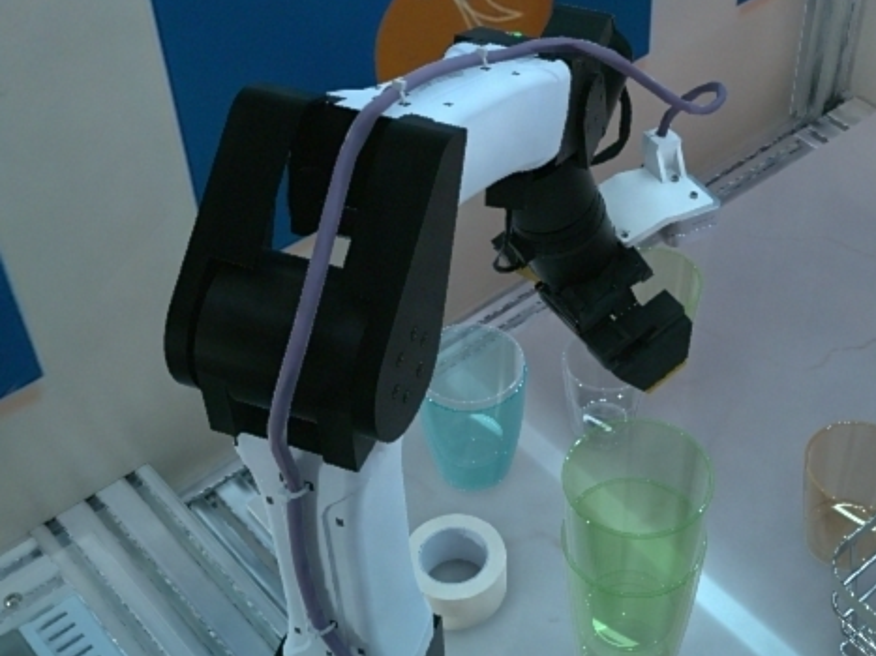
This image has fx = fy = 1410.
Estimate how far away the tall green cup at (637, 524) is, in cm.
77.4
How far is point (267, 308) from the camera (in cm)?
53.3
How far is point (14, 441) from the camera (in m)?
0.900
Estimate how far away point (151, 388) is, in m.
0.962
